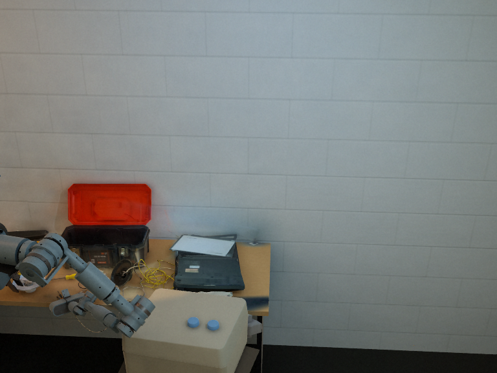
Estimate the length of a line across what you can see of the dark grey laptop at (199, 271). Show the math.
Real size ≈ 30.6 cm
Edges: (175, 272), (240, 271)
Size in the image = √((240 − 175)² + (272 − 271)²) = 65 px
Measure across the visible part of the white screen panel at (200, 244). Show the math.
Real size ≈ 30.6 cm
Edges: (175, 241), (230, 248)
Size in the image = √((230 − 175)² + (248 − 241)²) = 55 px
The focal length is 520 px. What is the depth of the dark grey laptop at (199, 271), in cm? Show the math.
Depth = focal length × real size / size in the image = 520 × 30.6 / 65 = 244.8 cm
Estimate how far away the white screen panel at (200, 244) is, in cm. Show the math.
Depth = focal length × real size / size in the image = 520 × 30.6 / 55 = 289.3 cm
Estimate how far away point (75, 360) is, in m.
3.031
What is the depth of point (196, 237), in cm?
278.4
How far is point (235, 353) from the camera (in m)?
2.042
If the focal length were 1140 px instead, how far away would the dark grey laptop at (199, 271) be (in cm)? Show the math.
Depth = focal length × real size / size in the image = 1140 × 30.6 / 65 = 536.7 cm
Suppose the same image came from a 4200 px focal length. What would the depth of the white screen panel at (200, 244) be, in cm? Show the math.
Depth = focal length × real size / size in the image = 4200 × 30.6 / 55 = 2336.7 cm
